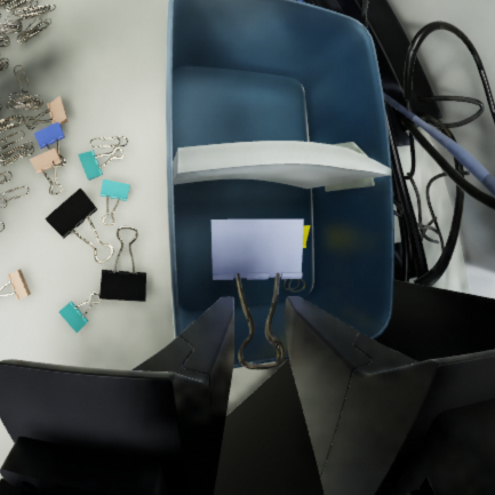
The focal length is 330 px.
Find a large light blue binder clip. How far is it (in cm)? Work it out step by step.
Position in the image: (254, 242)
Edge pixels: (257, 219), (257, 370)
Apparent size = 370 - 219 = 151 px
True size ≈ 5.0 cm
Distance = focal length × true size / apparent size = 330 × 5.0 / 151 = 10.9 cm
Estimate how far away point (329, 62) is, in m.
0.215
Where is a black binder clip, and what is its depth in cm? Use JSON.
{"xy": [72, 212], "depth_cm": 21.8}
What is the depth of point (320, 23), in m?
0.173
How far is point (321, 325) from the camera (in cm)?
8.0
